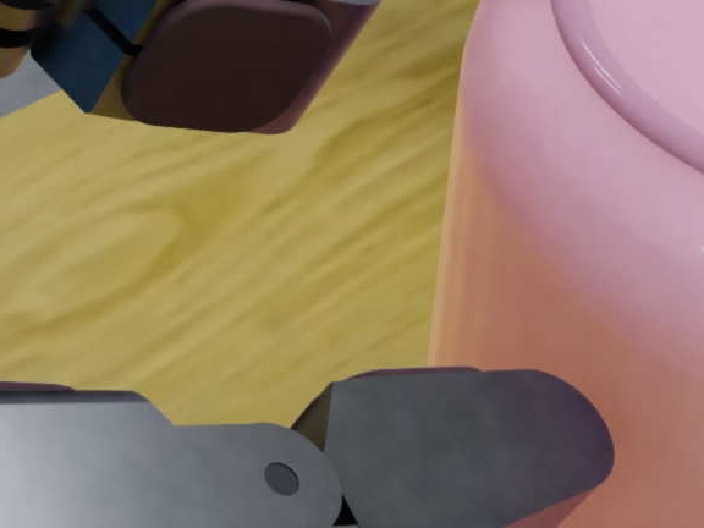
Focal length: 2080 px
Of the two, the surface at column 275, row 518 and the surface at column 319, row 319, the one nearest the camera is the surface at column 275, row 518.
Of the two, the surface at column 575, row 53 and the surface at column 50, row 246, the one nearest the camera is the surface at column 575, row 53.
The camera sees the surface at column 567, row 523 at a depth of 13.9 inches.
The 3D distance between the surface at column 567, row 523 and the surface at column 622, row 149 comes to 2.7 inches.
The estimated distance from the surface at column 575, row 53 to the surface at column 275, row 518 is 4.3 inches.
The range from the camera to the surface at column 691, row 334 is 12.3 inches.
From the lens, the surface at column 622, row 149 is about 12.7 inches away.
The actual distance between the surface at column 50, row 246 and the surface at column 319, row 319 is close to 3.2 inches.
